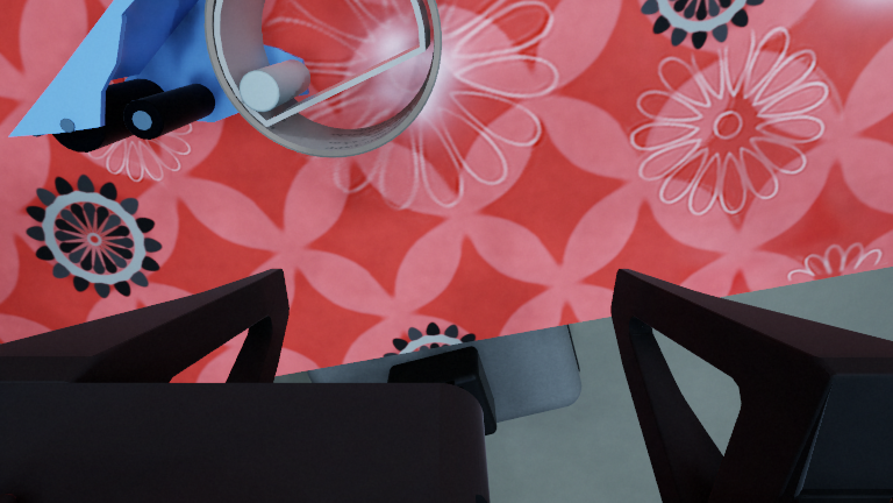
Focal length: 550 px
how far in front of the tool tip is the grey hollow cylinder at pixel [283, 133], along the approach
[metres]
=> That'd be 0.080m.
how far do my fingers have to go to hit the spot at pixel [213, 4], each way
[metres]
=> 0.081m to the left, 0.065m up and 0.078m forward.
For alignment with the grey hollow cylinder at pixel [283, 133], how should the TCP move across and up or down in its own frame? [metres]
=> It's 0.064m to the left and 0.019m up in the gripper's frame.
